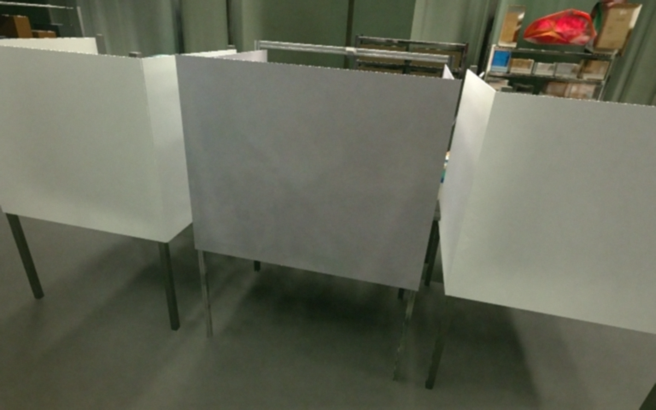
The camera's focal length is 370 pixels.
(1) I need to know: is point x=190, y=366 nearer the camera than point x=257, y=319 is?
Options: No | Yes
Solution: Yes
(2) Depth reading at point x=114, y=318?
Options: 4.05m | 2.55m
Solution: 2.55m
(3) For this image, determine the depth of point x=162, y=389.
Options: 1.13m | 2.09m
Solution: 2.09m
